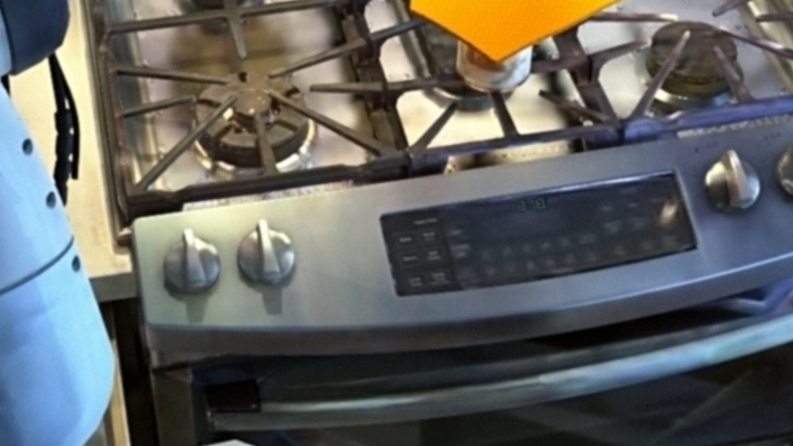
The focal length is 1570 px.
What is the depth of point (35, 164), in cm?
74.9
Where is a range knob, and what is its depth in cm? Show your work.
Pixel: (722, 185)
Edges: (711, 165), (751, 204)
Size in the image = sqrt((751 - 711)**2 + (204 - 165)**2) = 56 px
Actual size ~ 5.2 cm
Depth = focal length * actual size / size in the image = 1570 * 5.2 / 56 = 145.8 cm
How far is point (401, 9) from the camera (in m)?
1.77
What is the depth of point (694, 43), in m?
1.67
